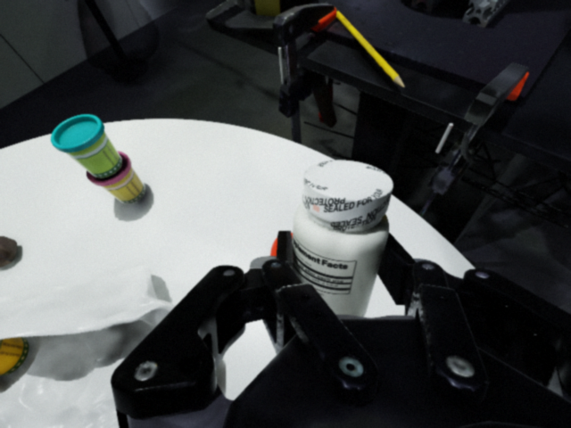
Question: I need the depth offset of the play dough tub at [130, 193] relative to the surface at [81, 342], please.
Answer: 78 millimeters

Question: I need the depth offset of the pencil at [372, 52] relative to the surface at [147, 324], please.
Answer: 69 millimeters

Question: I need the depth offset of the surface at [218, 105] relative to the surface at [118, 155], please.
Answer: 1223 millimeters

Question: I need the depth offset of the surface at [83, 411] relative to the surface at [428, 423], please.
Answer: 203 millimeters

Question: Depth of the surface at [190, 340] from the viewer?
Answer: 81 millimeters

